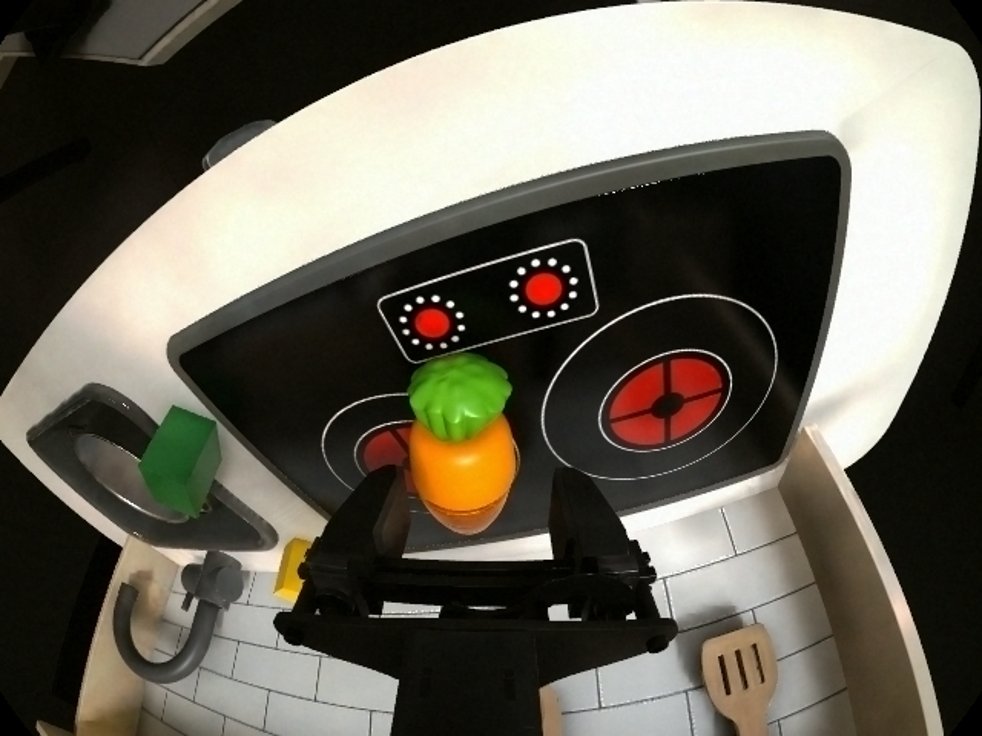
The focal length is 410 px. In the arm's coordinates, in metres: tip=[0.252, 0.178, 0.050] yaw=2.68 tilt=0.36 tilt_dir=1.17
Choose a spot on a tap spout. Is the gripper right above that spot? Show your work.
Tap spout: pixel (206, 624)
Going straight down, the gripper lands at: (478, 437)
Gap right in the image ≈ -0.235 m
Gap up in the image ≈ -0.190 m
Image right, in the arm's axes = (cos(yaw), sin(yaw)) = (cos(2.68), sin(2.68)) = (-0.895, 0.445)
Image up, in the arm's axes = (-sin(yaw), cos(yaw)) = (-0.445, -0.895)
Move = gap right * image right + gap up * image up = -0.235 * (-0.895, 0.445) + (-0.190) * (-0.445, -0.895) = (0.295, 0.065) m
Target = tip + move = (0.252, 0.178) + (0.295, 0.065) = (0.547, 0.243) m
Distance to move = sqrt(0.295^2 + 0.065^2) = 0.302 m
Lined up (within 0.02 m)? 0.302 >= 0.02, so no
